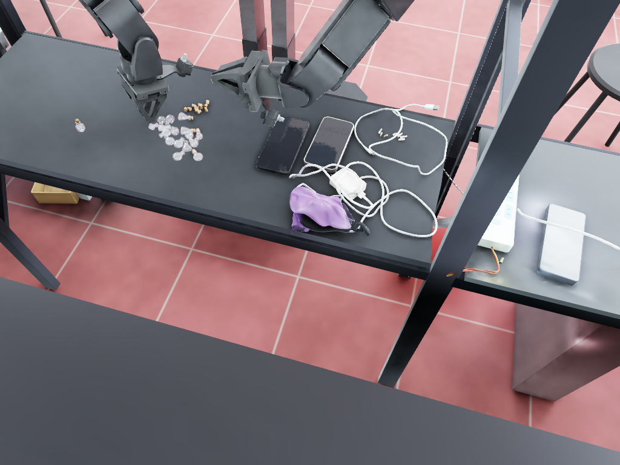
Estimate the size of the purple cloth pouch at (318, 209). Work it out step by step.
True span: about 10.8 cm
Endpoints: (291, 209), (348, 210)
Apparent span = sqrt((348 - 291)^2 + (210 - 209)^2) = 57 px
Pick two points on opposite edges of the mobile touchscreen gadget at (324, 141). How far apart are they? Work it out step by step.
True span: about 7.5 cm
Endpoints: (313, 137), (345, 150)
Apparent span = sqrt((345 - 313)^2 + (150 - 137)^2) = 35 px
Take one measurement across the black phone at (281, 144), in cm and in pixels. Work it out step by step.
True span: about 7.6 cm
Endpoints: (267, 138), (298, 151)
Apparent span = sqrt((298 - 267)^2 + (151 - 138)^2) = 34 px
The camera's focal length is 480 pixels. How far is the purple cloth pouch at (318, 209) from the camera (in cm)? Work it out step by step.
Depth = focal length * true span / apparent span = 480 * 10.8 / 57 = 90.9 cm
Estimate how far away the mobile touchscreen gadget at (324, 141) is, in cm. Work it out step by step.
Depth = focal length * true span / apparent span = 480 * 7.5 / 35 = 102.9 cm
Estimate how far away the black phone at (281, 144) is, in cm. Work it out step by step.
Depth = focal length * true span / apparent span = 480 * 7.6 / 34 = 107.3 cm
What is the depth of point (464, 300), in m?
1.63
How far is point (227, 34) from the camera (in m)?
2.41
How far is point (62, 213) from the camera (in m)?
1.79
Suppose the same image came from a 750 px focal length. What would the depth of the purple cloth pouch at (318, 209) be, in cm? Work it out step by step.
Depth = focal length * true span / apparent span = 750 * 10.8 / 57 = 142.1 cm
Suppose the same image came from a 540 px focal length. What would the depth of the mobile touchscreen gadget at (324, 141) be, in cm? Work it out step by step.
Depth = focal length * true span / apparent span = 540 * 7.5 / 35 = 115.7 cm
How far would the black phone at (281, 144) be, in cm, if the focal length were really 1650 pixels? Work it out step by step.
Depth = focal length * true span / apparent span = 1650 * 7.6 / 34 = 368.8 cm
